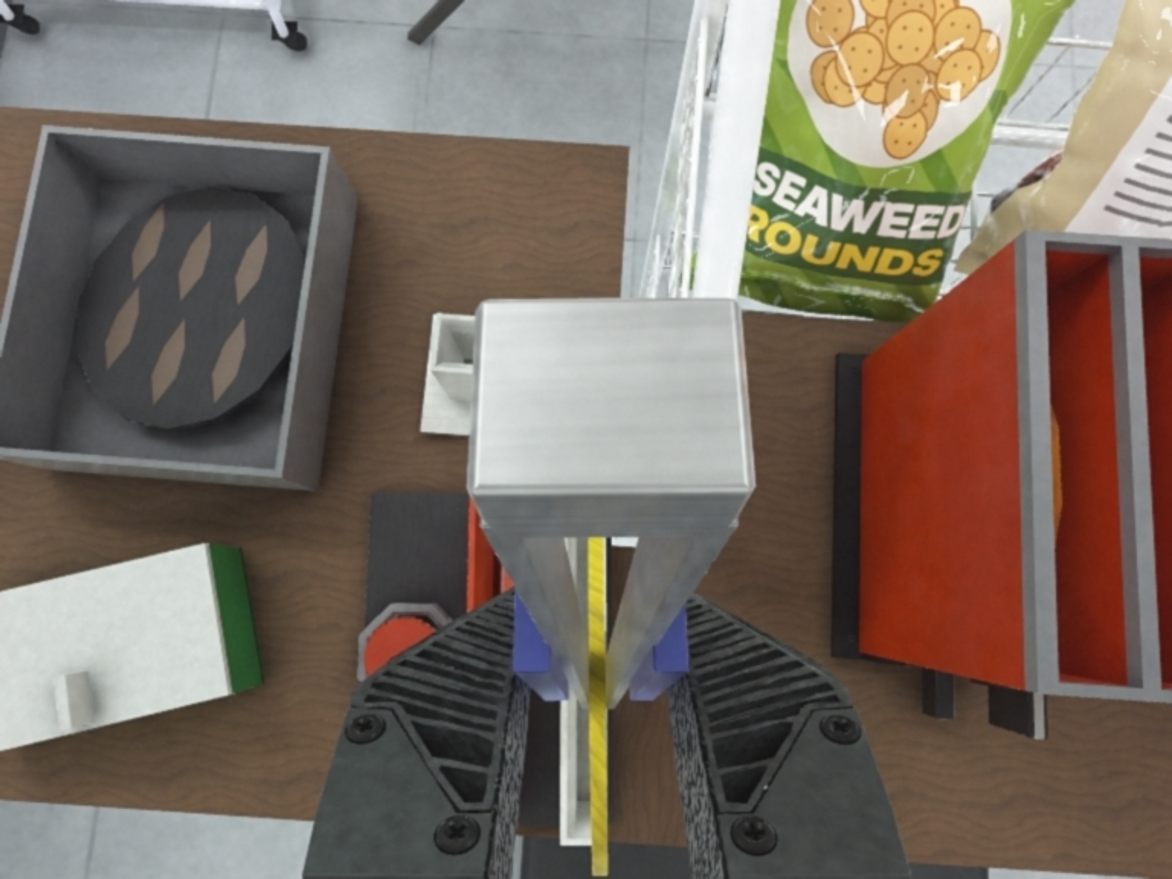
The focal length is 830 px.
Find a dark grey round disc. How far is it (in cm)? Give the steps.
Location: (188, 310)
Opposite edges: (170, 430), (205, 187)
Size in the image = √((205 - 170)² + (430 - 187)²) = 246 px
Physical size ≈ 14.7 cm
Depth = focal length · physical size / size in the image = 830 · 14.7 / 246 = 49.6 cm
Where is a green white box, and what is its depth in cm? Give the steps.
Location: (124, 629)
Opposite edges: (102, 568), (137, 716)
Size in the image = √((137 - 102)² + (716 - 568)²) = 152 px
Physical size ≈ 7.6 cm
Depth = focal length · physical size / size in the image = 830 · 7.6 / 152 = 41.5 cm
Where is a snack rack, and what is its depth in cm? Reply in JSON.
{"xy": [740, 107], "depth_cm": 28.5}
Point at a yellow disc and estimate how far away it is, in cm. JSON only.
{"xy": [598, 556], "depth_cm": 26.5}
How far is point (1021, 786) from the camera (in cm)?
44.5
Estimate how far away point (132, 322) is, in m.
0.471
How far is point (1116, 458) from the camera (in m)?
0.297
